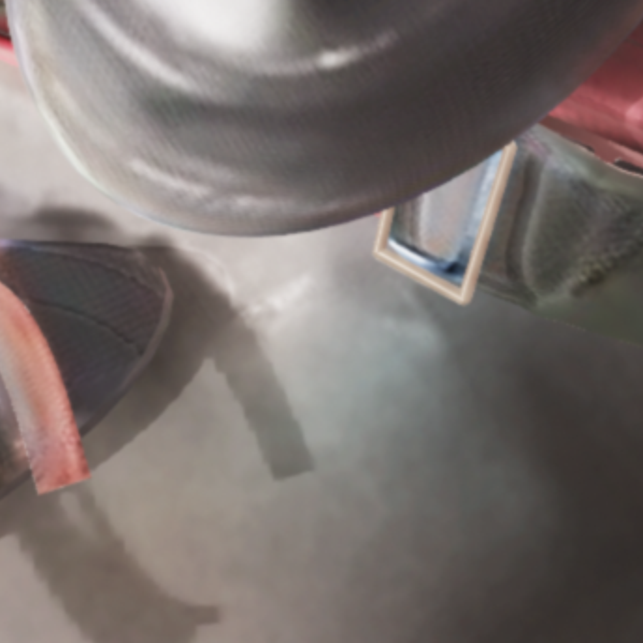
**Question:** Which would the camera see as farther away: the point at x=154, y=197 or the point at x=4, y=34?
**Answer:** The point at x=4, y=34

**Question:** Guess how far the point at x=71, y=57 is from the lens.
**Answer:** Roughly 329mm

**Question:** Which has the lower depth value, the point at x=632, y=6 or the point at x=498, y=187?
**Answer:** The point at x=632, y=6

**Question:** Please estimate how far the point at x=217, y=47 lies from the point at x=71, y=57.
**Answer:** Roughly 26mm

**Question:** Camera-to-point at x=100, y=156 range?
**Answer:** Roughly 335mm

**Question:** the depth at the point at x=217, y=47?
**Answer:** Roughly 317mm

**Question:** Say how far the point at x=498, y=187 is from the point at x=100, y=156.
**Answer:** Roughly 169mm

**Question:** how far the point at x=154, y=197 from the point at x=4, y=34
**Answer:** Roughly 217mm

